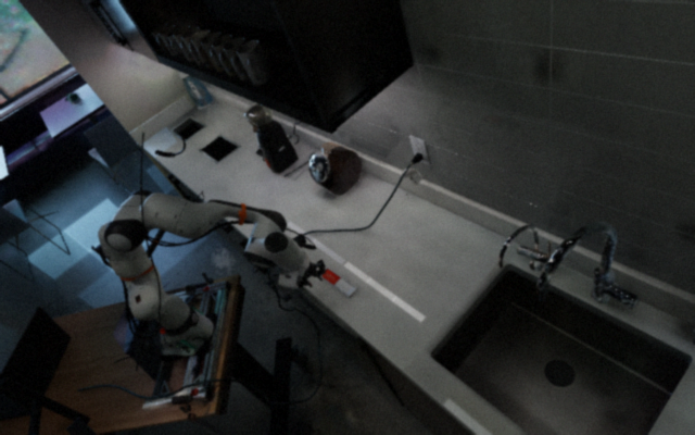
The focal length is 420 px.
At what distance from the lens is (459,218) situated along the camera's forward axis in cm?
159.9

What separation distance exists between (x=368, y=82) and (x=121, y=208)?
0.815 m

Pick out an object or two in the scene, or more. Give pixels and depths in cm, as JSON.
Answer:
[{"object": "black coffee appliance", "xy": [285, 154], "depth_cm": 212.0}, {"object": "dirty sign", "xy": [333, 281], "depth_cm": 158.6}, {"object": "mug", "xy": [255, 58], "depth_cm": 131.9}]

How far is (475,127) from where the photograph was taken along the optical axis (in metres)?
1.237

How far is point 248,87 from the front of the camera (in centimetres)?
140.0

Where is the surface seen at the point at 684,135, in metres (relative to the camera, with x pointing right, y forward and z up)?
(0.652, 0.815, 0.158)

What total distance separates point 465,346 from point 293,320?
1.375m

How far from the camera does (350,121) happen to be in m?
1.775

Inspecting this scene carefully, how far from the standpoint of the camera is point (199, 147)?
2.644 meters

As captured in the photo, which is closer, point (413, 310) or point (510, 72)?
point (510, 72)

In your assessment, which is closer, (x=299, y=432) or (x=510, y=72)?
(x=510, y=72)

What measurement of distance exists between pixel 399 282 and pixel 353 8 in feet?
2.912

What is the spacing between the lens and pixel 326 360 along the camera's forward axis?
234.5cm

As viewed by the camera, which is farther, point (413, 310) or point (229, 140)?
point (229, 140)

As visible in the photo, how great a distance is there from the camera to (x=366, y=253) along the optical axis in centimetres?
162.8

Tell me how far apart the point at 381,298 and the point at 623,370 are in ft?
2.541

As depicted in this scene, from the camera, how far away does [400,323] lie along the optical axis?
4.539 feet

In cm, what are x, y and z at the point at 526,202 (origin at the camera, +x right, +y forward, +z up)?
(54.9, 129.7, 4.5)
